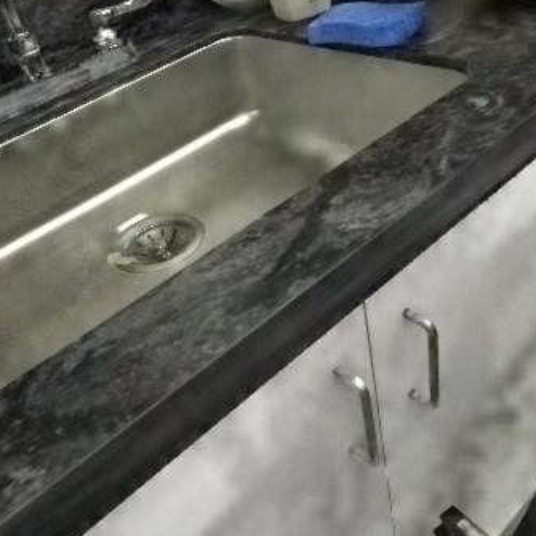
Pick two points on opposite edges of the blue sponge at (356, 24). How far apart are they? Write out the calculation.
True span ≈ 12.5 cm
Edges: (310, 24), (423, 24)
Apparent span = 423 - 310 = 113 px
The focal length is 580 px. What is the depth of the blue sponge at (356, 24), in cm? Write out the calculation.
Depth = focal length × true span / apparent span = 580 × 12.5 / 113 = 64.2 cm
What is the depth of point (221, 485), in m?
0.39
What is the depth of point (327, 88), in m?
0.73
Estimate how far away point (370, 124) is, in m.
0.71
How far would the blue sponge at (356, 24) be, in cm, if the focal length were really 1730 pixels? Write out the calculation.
Depth = focal length × true span / apparent span = 1730 × 12.5 / 113 = 191.4 cm
